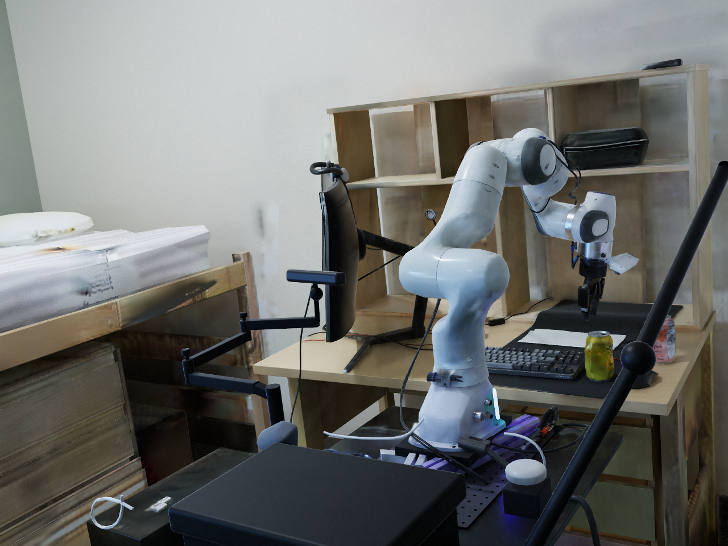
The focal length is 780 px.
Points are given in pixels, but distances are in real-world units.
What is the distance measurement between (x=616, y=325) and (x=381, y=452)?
1.057m

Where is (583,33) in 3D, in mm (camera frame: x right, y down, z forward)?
(716, -781, 2529)

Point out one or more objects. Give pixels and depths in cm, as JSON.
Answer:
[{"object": "computer monitor", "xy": [351, 242], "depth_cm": 219.8}, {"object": "white paper", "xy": [567, 336], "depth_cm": 233.6}, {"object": "black zip case", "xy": [598, 148], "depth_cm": 230.0}, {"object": "yellow soda can", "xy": [601, 372], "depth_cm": 194.0}]

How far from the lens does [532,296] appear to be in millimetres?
2813

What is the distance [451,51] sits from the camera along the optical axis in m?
2.777

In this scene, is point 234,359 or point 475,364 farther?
point 234,359

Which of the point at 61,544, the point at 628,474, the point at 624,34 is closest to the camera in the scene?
the point at 628,474

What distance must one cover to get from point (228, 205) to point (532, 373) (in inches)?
73.67

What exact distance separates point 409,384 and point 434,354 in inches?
19.48

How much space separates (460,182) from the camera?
5.420 feet

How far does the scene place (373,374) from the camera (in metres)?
2.204

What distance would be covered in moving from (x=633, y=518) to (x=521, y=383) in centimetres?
49.3

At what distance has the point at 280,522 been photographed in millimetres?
1182

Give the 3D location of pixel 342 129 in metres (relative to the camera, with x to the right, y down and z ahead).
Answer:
(-0.079, -0.519, 2.806)

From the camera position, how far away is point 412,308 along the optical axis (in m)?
2.830

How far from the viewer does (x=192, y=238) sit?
10.292 feet

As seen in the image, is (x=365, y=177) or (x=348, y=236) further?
(x=365, y=177)

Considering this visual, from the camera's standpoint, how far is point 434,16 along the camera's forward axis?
278.3cm
